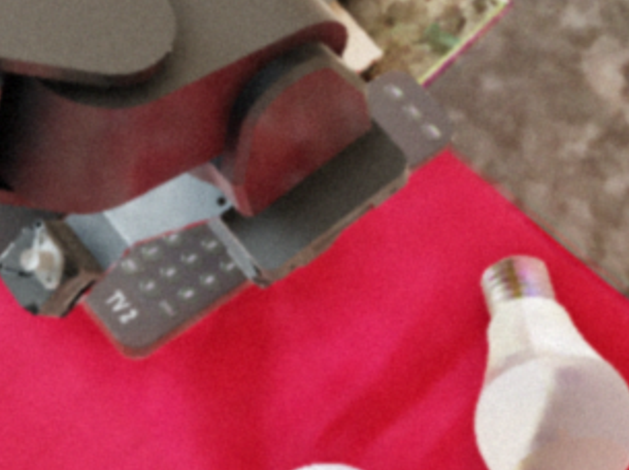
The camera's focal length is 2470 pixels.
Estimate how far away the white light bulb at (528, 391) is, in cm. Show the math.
Real size ≈ 5.4 cm
Opposite edges: (474, 429), (592, 348)
Size in pixels = sqrt((592 - 474)^2 + (429 - 348)^2) = 143 px
Distance = focal length * real size / size in pixels = 2470 * 5.4 / 143 = 93.3 cm
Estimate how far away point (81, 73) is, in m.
0.74
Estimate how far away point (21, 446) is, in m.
0.97
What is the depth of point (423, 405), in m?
0.97
